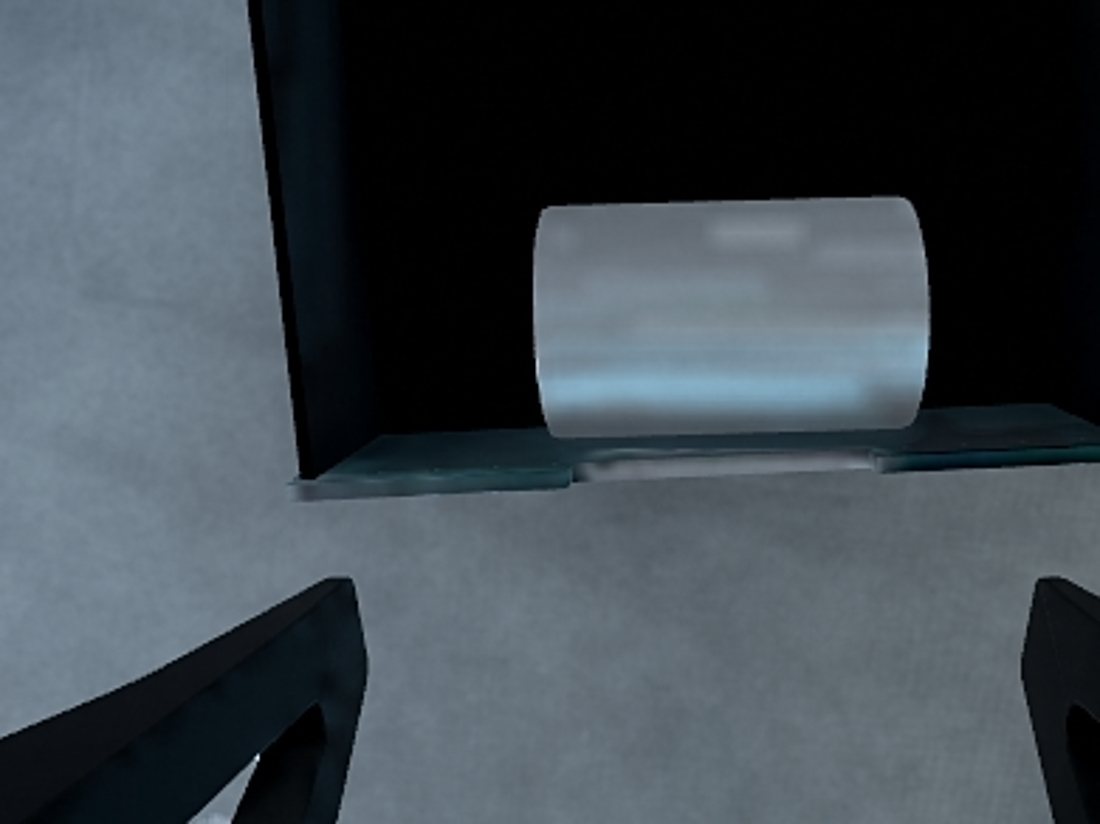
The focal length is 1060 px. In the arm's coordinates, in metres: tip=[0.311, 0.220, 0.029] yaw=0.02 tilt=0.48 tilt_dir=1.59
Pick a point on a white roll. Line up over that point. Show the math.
White roll: pixel (731, 328)
Where the gripper would land: (692, 517)
Error right in the picture ~ 0.006 m
Error up in the picture ~ 0.036 m
Picture right, in the arm's axes = (cos(yaw), sin(yaw)) = (cos(0.02), sin(0.02)) = (1.000, 0.020)
Picture up, in the arm's axes = (-sin(yaw), cos(yaw)) = (-0.020, 1.000)
Move = error right * picture right + error up * picture up = 0.006 * (1.000, 0.020) + 0.036 * (-0.020, 1.000) = (0.005, 0.036) m
New position = tip + move = (0.311, 0.220) + (0.005, 0.036) = (0.316, 0.256) m
Length of the move = sqrt(0.005**2 + 0.036**2) = 0.036 m
Already lined up (within 0.02 m)? 0.036 >= 0.02, so no
